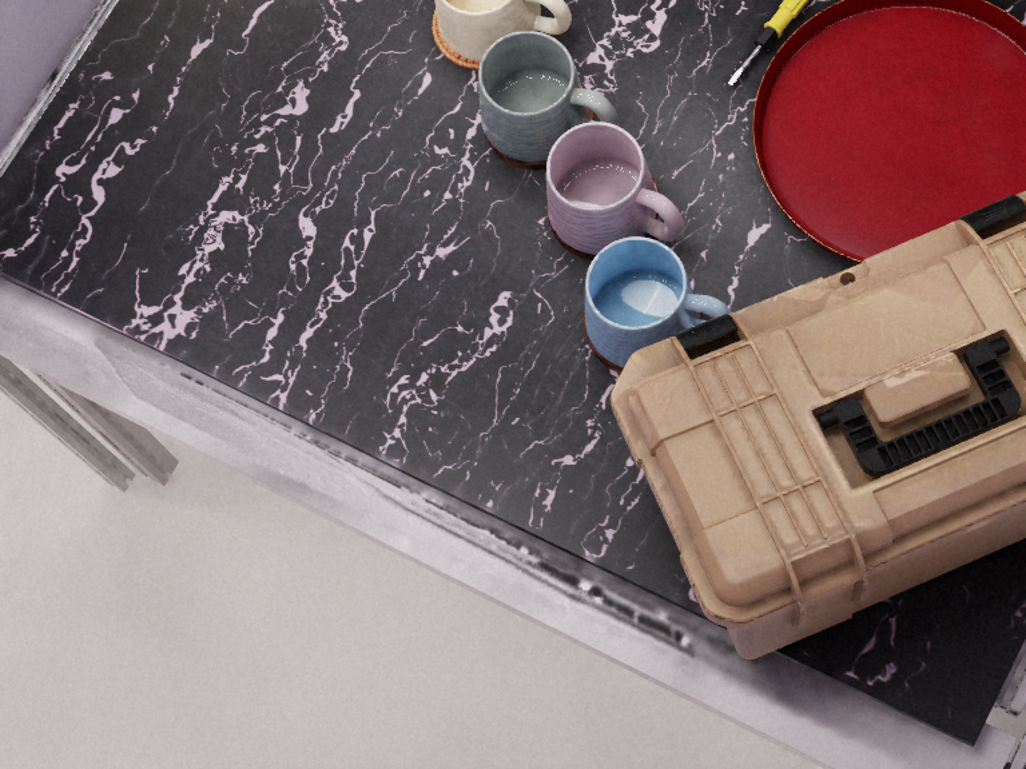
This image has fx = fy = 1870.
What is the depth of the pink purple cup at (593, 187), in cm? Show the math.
Actual span ≈ 9.9 cm
Edges: (546, 196), (651, 177)
Span in pixels = √((651 − 546)² + (196 − 177)²) = 107 px
Distance = focal length × actual span ÷ span in pixels = 1870 × 9.9 ÷ 107 = 173.0 cm
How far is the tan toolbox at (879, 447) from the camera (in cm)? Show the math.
Actual span ≈ 27.6 cm
Edges: (810, 281), (934, 578)
Span in pixels = √((934 − 810)² + (578 − 281)²) = 322 px
Distance = focal length × actual span ÷ span in pixels = 1870 × 27.6 ÷ 322 = 160.3 cm
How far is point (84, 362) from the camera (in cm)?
185.0
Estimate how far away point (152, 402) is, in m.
1.83
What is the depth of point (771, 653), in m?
1.67
